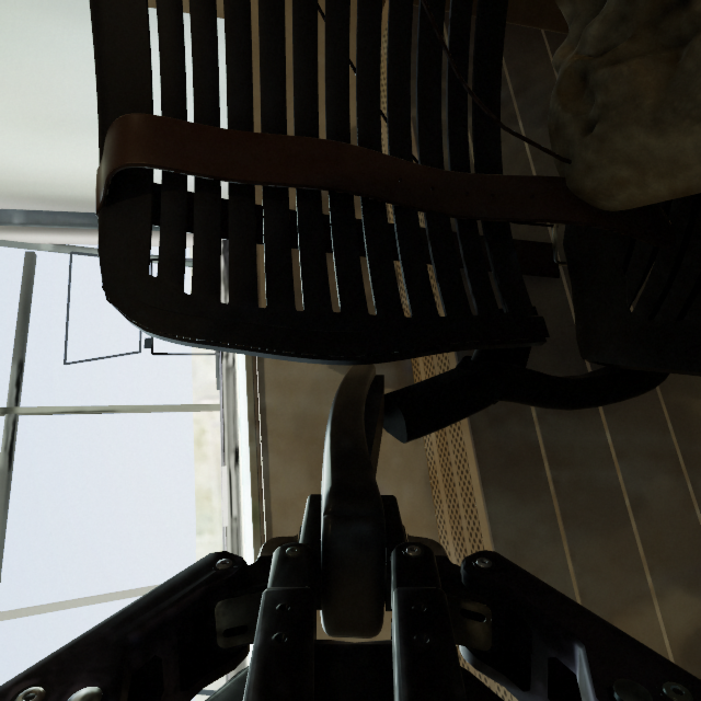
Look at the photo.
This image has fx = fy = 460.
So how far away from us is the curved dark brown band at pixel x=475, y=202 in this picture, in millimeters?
360 mm

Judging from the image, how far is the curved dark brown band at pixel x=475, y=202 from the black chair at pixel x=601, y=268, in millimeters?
163 mm

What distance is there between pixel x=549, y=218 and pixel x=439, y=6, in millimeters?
185 mm

